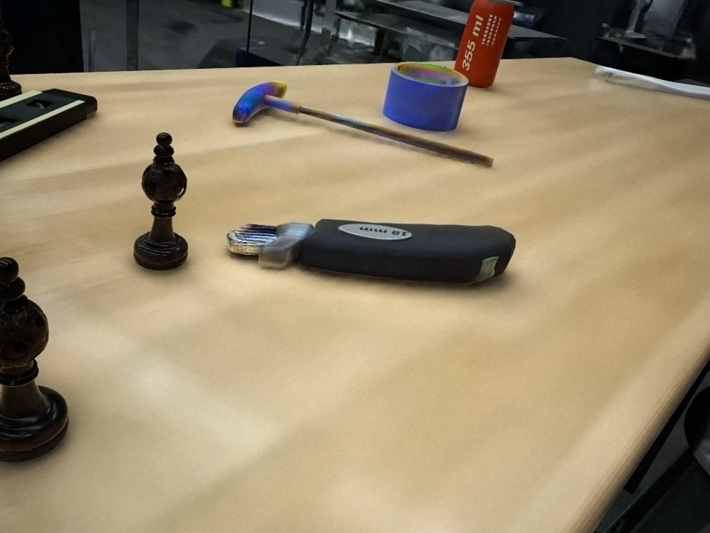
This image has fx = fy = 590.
Point (x=602, y=173) or point (x=80, y=108): which one is farther away from the camera?
point (x=602, y=173)

Please tell me the depth of the blue tape roll at (x=417, y=95) as seen from the camera. I need it in inches.
24.6 in

What margin of depth does the red soda can at (x=485, y=54) have over point (x=336, y=511) in inches?
26.6 in

Give me the range from the camera to point (x=570, y=252). I need it in inches.
16.8 in

Hey, which is nearer the camera, point (x=546, y=203) or point (x=245, y=333)?
point (x=245, y=333)

